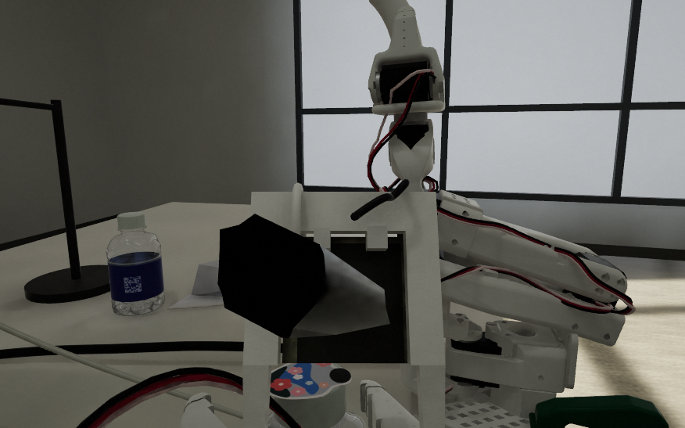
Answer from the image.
What's the distance from my viewpoint to the white robot arm component located at x=412, y=48? Use inches. Number only. 10.7
What's the distance from my viewpoint to the surface at x=223, y=380? Use inches. Number only. 4.9
What's the distance from my viewpoint to the surface at x=509, y=314? Use inches. Number only. 11.3
What's the distance from my viewpoint to the surface at x=362, y=343? Use inches. Number only. 4.1
